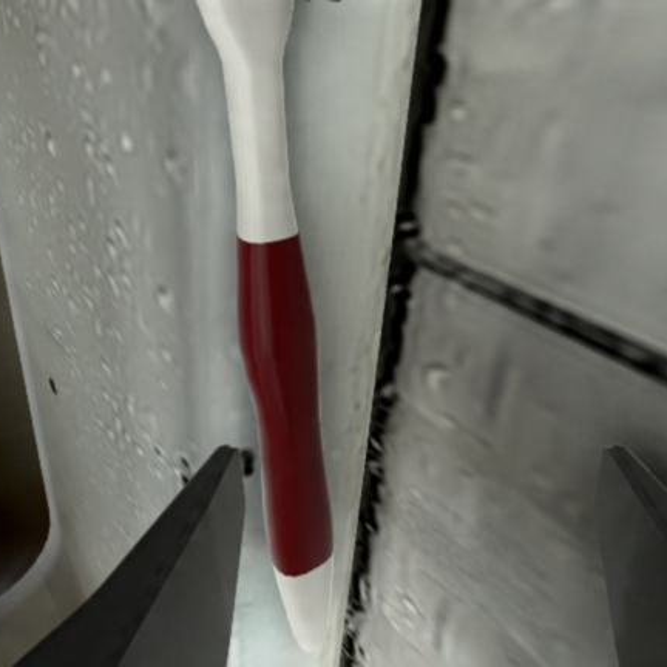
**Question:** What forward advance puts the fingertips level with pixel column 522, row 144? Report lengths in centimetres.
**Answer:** Pixel column 522, row 144: 2.6 cm.

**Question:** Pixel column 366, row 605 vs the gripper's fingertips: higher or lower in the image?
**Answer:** Pixel column 366, row 605 is lower in the image.

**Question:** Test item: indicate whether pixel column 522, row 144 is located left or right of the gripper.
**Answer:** Right, that's it.

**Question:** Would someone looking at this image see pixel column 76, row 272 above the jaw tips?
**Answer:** Yes.

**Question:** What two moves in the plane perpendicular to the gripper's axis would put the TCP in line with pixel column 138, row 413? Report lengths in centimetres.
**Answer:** Move the gripper 6.6 cm to the left and 1.5 cm down.

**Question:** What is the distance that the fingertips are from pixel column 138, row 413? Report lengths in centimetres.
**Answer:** 8.2 cm from the fingertips.

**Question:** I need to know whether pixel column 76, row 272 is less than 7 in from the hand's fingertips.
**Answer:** Yes.

